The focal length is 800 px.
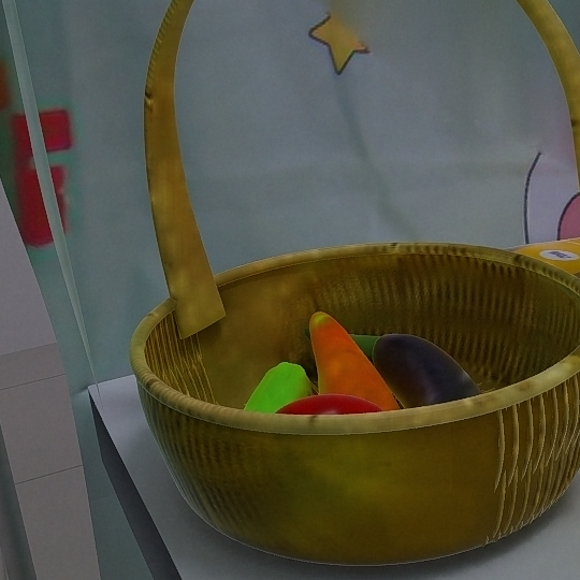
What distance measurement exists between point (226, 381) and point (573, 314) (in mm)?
217

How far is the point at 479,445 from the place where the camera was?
1.067ft

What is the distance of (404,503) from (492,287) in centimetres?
21.8

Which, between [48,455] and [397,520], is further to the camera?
[48,455]

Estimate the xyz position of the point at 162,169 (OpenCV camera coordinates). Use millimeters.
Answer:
(-74, -70, 467)

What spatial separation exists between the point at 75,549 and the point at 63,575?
0.260 ft

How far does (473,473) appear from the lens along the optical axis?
0.33 meters

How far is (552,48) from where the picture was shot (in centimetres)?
32.2

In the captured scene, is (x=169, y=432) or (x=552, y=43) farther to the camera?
(x=169, y=432)

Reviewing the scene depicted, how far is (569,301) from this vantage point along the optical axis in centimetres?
45.0

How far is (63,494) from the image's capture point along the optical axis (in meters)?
1.84

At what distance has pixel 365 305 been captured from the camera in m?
0.55

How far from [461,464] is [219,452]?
101 millimetres

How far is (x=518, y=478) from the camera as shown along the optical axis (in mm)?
344

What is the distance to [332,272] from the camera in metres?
0.55

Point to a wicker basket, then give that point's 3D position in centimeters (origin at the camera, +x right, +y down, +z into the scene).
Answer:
(446,465), at (6.3, 7.1, 32.4)

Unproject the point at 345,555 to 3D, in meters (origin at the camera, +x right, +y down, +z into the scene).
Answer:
(0.024, 0.116, 0.351)
